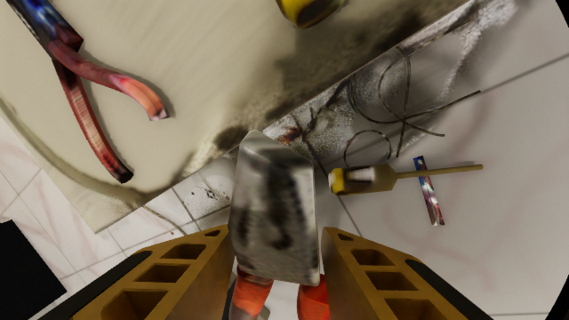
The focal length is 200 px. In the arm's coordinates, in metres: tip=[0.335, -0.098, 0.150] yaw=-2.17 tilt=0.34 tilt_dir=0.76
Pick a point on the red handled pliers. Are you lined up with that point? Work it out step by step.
Red handled pliers: pixel (34, 13)
Where the gripper would land: (332, 132)
Gap right in the picture: about -0.170 m
Gap up in the picture: about 0.102 m
Picture right, in the arm's axes = (cos(yaw), sin(yaw)) = (cos(-2.17), sin(-2.17)) = (-0.564, -0.826)
Picture up, in the arm's axes = (-sin(yaw), cos(yaw)) = (0.826, -0.564)
Move = gap right * picture right + gap up * picture up = -0.170 * (-0.564, -0.826) + 0.102 * (0.826, -0.564) = (0.180, 0.083) m
Goal = tip + move = (0.335, -0.098) + (0.180, 0.083) = (0.515, -0.015) m
Length of the move = sqrt(0.180^2 + 0.083^2) = 0.198 m
Lined up (within 0.02 m)? 0.198 >= 0.02, so no
